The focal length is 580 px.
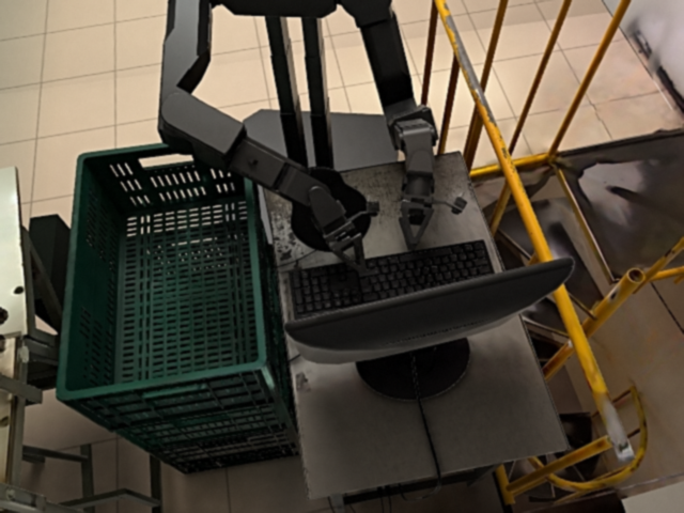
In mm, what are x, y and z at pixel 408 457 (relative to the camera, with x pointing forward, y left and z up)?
(1100, -127, -384)

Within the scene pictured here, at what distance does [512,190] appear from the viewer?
1233mm

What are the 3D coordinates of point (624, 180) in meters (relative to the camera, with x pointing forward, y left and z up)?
(2.327, -1.139, 0.308)

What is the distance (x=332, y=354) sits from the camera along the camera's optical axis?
92.1 cm

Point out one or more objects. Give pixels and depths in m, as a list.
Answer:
- yellow metal railing (472, 80): 1.384 m
- green plastic crate (102, 403): 1.135 m
- black monitor (461, 316): 0.878 m

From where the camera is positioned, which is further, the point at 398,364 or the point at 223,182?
the point at 223,182

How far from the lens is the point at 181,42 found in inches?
47.92

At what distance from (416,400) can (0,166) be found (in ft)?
7.156

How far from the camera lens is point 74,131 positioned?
254.6 cm

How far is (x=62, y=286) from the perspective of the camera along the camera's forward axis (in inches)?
60.12

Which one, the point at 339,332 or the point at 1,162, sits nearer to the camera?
the point at 339,332

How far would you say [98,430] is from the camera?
6.269 feet

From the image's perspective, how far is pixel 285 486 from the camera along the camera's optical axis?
1.806 metres

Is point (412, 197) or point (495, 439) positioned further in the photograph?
point (412, 197)

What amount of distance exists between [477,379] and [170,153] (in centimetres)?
87.7

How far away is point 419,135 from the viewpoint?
122.5cm

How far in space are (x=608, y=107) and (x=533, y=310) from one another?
37.04 inches

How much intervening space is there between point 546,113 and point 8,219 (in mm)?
2123
